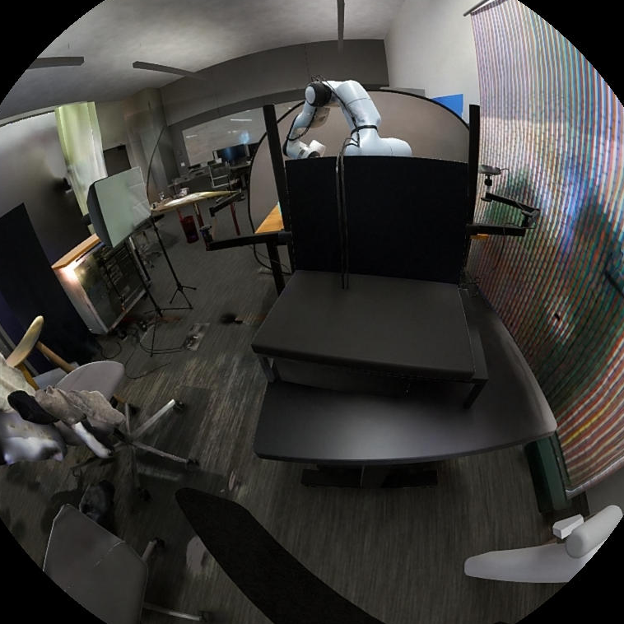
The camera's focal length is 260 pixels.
Query: What's the z-distance of the softbox light at (123, 215) from the camera? Use cm.
Result: roughly 125.0 centimetres
Query: How far is the wooden furniture at (22, 348) from me, looking through this camera? Use cm.
Result: roughly 74.9 centimetres
Query: Can you tell how far pixel (337, 114) is from the camera? Use cm.
Result: roughly 145.5 centimetres
Query: Out of pixel (96, 385) and pixel (450, 266), which one is the farther away?
Result: pixel (96, 385)
Query: From the camera, how far is pixel (389, 284)? Use cm.
Result: roughly 55.2 centimetres
Query: So how far is the softbox light at (123, 215) from the wooden furniture at (22, 348)? Use cm.
Result: roughly 103.3 centimetres
Query: Please report the distance between the lens and pixel (48, 420). Use cm.
Result: roughly 42.3 centimetres
